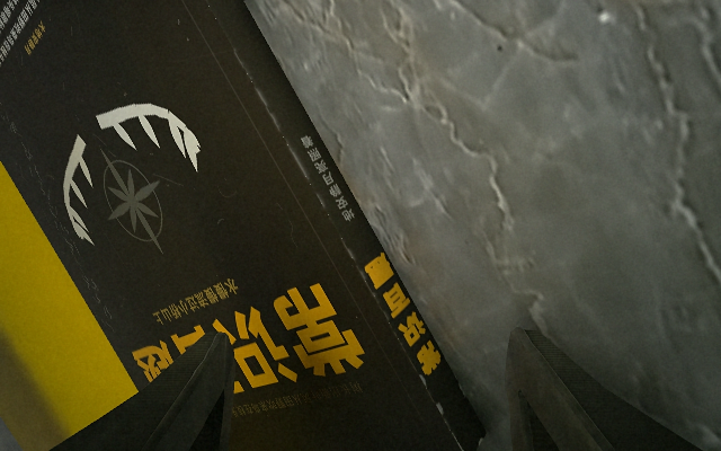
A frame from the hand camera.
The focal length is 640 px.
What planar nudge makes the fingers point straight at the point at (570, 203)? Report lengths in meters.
I'd say 0.042 m to the right and 0.032 m up.

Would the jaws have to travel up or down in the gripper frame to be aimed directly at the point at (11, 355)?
To aim directly at the point at (11, 355), the end effector must shift, in its own frame, down.

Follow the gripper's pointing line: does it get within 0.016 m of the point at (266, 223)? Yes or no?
no

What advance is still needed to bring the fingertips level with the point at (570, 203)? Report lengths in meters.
Around 0.014 m forward.

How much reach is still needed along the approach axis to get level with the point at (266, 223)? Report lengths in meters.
Approx. 0.047 m.

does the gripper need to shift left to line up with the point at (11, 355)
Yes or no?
yes

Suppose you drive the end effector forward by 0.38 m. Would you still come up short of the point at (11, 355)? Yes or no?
no

